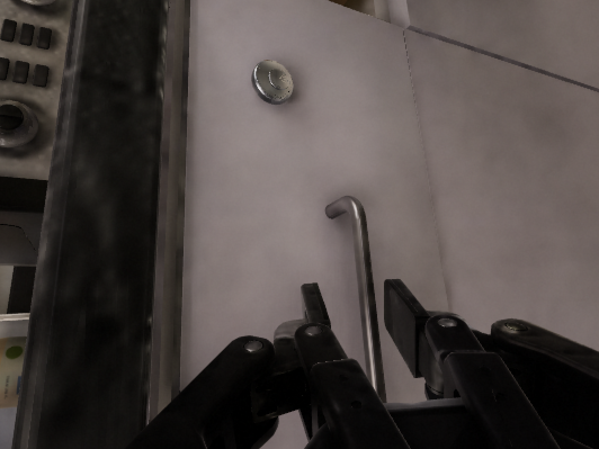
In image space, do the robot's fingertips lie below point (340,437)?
no
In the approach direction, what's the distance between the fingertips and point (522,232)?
0.110 metres
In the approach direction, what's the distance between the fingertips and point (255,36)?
0.087 metres
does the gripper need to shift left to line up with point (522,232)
no
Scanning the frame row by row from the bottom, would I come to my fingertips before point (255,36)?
yes
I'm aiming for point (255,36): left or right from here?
left
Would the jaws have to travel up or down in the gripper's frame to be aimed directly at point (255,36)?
up
